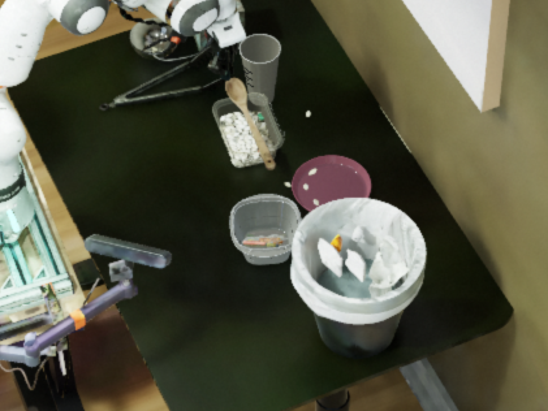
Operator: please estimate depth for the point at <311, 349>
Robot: About 4.52 m.
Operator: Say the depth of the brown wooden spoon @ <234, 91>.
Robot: About 4.92 m.
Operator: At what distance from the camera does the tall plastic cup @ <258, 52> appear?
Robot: About 4.94 m.
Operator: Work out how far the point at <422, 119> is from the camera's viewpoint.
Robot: About 4.73 m.
